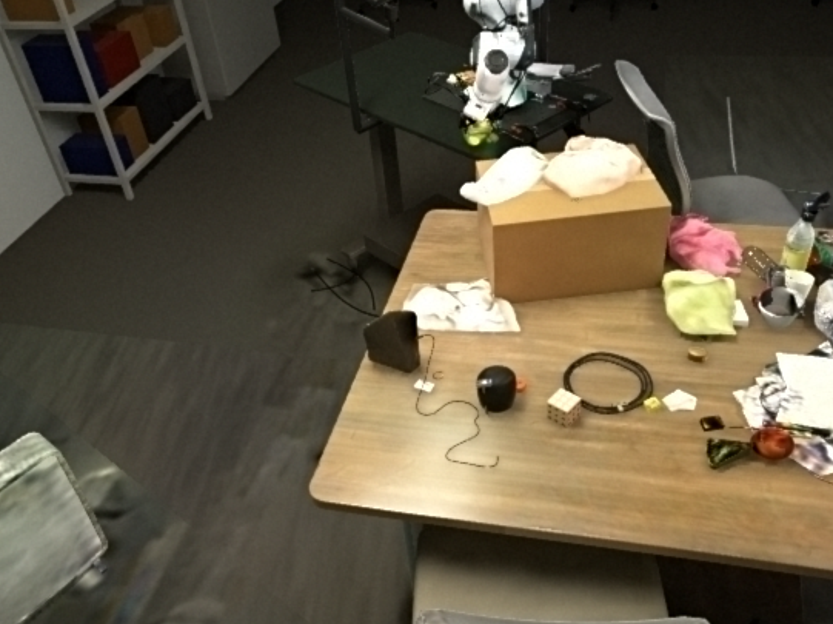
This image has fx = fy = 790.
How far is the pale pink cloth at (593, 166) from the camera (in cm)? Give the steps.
Real span ~ 25.1 cm
Edges: (549, 166), (641, 166)
Span in pixels = 641 - 549 = 92 px
Depth = focal length * real span / span in pixels = 790 * 25.1 / 92 = 215.5 cm
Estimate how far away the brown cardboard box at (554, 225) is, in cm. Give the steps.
Real span ~ 53.0 cm
Edges: (478, 234), (670, 213)
Span in pixels = sqrt((670 - 478)**2 + (234 - 213)**2) = 193 px
Depth = focal length * real span / span in pixels = 790 * 53.0 / 193 = 216.9 cm
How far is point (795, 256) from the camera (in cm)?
211.6
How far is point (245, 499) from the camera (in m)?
2.681
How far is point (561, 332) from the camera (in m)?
2.092
